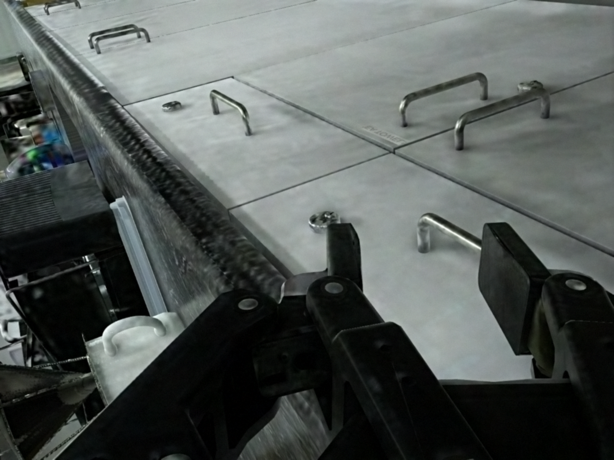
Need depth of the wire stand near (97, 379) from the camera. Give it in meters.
roughly 0.521 m
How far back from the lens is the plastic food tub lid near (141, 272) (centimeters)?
roughly 77.1 cm
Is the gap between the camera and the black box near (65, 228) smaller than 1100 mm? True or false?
true
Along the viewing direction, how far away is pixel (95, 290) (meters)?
roughly 0.792 m
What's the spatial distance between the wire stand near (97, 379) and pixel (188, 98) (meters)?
roughly 0.401 m
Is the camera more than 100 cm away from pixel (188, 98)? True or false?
false
